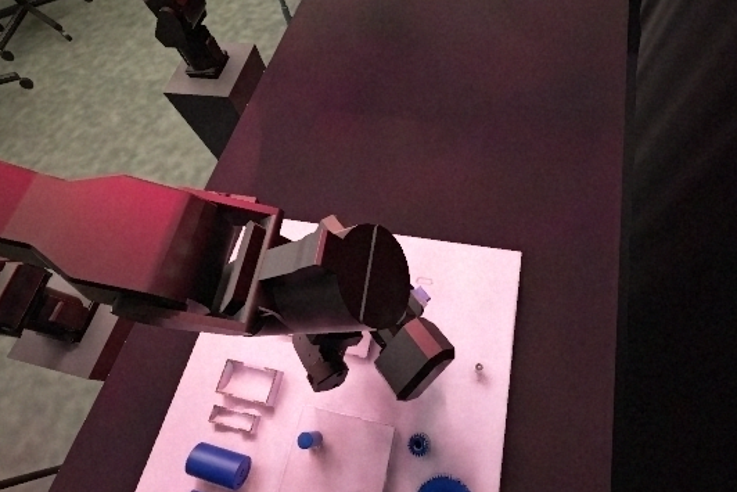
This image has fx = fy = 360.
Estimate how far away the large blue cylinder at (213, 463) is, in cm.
37.7
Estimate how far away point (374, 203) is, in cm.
51.5
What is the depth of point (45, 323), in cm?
44.6
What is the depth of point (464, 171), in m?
0.515
